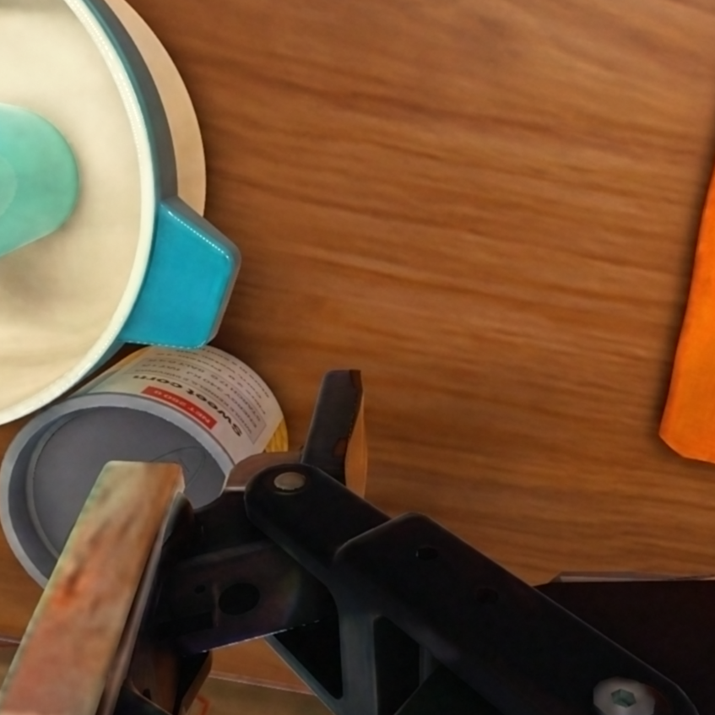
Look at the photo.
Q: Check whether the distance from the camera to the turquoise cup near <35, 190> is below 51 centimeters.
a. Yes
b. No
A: a.
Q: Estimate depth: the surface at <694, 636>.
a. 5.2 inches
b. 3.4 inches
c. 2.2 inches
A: b.
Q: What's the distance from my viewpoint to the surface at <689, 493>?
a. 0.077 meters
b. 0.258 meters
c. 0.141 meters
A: b.
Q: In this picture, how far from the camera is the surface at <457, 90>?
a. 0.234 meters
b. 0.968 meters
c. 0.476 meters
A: a.
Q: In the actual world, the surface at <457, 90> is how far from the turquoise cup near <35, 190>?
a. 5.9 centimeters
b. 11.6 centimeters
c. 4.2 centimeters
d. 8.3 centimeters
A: b.
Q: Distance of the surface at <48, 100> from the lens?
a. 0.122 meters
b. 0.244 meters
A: b.
